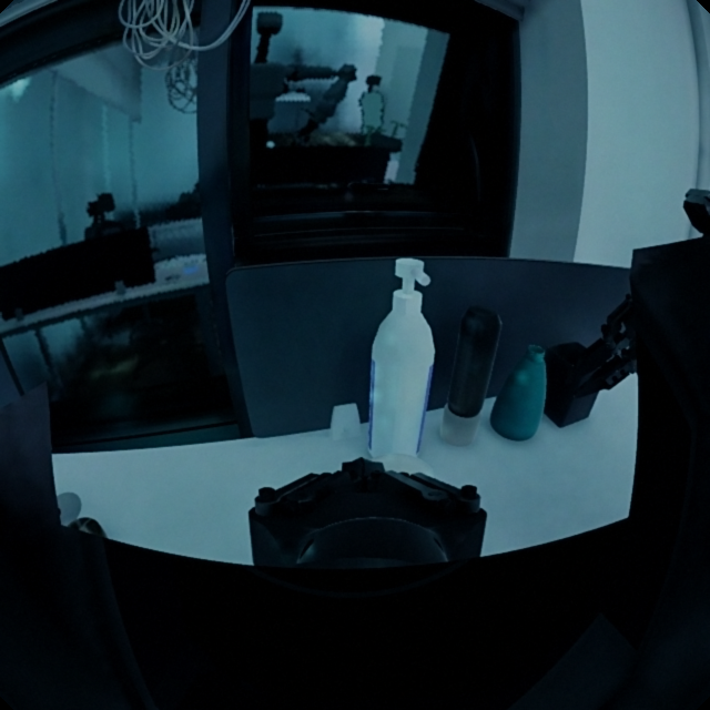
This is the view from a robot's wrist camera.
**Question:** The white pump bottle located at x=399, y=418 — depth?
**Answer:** Roughly 0.388 meters.

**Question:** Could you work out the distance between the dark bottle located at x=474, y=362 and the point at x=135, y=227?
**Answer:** Roughly 0.812 meters.

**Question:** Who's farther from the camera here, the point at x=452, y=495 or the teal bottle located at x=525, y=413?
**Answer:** The teal bottle located at x=525, y=413.

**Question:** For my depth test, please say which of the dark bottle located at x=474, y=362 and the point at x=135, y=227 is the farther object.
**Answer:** The point at x=135, y=227.

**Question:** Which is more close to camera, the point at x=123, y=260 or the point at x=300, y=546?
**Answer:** The point at x=300, y=546.

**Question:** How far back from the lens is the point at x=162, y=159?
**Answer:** Roughly 0.627 meters.

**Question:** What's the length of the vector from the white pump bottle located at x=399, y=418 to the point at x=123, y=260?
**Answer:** Roughly 0.782 meters.

